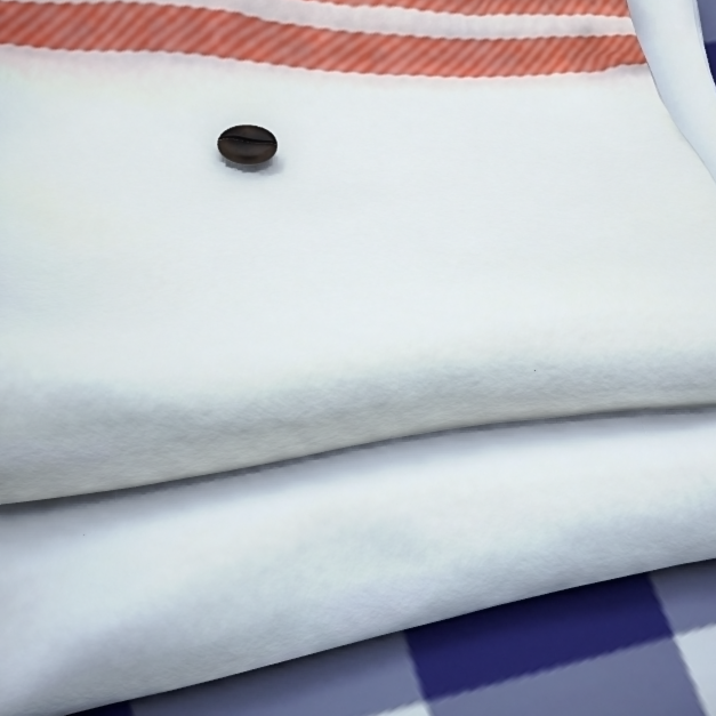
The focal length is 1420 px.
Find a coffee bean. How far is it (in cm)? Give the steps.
Location: (238, 137)
Edges: (216, 145), (277, 145)
Span in pixels = 277 - 216 = 61 px
Physical span: about 1.0 cm
Depth = focal length * physical span / span in pixels = 1420 * 1.0 / 61 = 23.3 cm
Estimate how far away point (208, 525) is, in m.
0.209
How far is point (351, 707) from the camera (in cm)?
21.8
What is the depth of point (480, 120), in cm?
25.8
